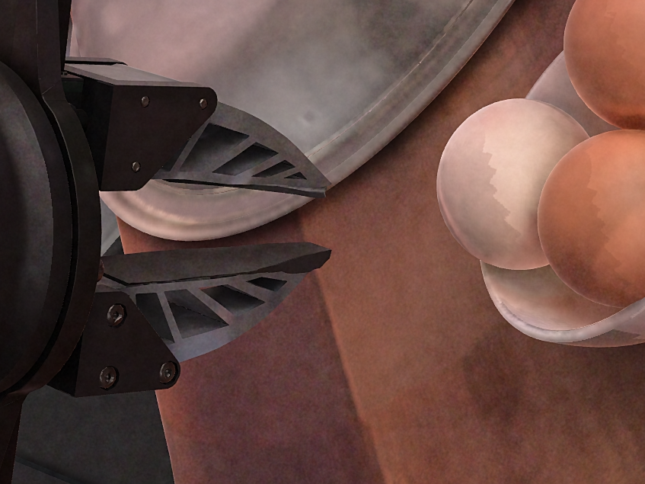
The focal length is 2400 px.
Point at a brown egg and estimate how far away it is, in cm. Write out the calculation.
Position in the image: (613, 187)
Edge pixels: (608, 132), (608, 306)
Size in the image = 306 - 132 = 174 px
Physical size ≈ 4.5 cm
Depth = focal length × physical size / size in the image = 2400 × 4.5 / 174 = 62.1 cm
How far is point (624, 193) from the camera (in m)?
0.609
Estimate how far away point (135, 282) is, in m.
0.566
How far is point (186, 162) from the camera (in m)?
0.577
